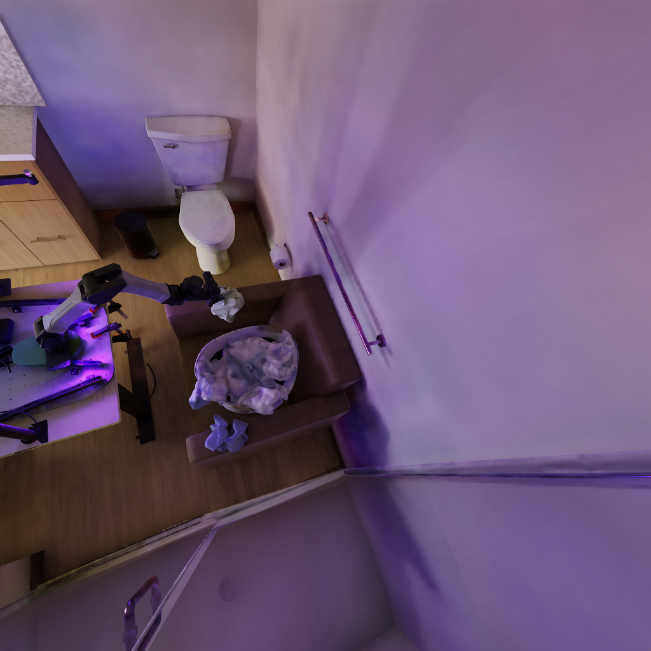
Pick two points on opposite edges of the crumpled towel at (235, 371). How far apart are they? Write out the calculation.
Real size ≈ 37.8 cm
Opposite edges: (196, 369), (290, 375)
Size in the image = √((290 - 196)² + (375 - 369)²) = 94 px
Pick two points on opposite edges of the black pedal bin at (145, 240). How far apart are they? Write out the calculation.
Real size ≈ 21.4 cm
Opposite edges: (123, 243), (150, 228)
Size in the image = √((150 - 123)² + (243 - 228)²) = 31 px
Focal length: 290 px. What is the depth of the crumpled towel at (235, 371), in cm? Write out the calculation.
Distance from the camera = focal length × real size / size in the image = 290 × 37.8 / 94 = 116.6 cm
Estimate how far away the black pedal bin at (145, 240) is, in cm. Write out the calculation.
Distance from the camera = focal length × real size / size in the image = 290 × 21.4 / 31 = 200.2 cm
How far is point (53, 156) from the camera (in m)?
1.73
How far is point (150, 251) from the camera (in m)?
2.23
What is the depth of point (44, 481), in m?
1.53
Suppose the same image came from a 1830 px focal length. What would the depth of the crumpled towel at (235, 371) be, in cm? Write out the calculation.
Distance from the camera = focal length × real size / size in the image = 1830 × 37.8 / 94 = 735.9 cm
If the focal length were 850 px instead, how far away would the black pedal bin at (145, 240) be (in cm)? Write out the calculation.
Distance from the camera = focal length × real size / size in the image = 850 × 21.4 / 31 = 586.8 cm
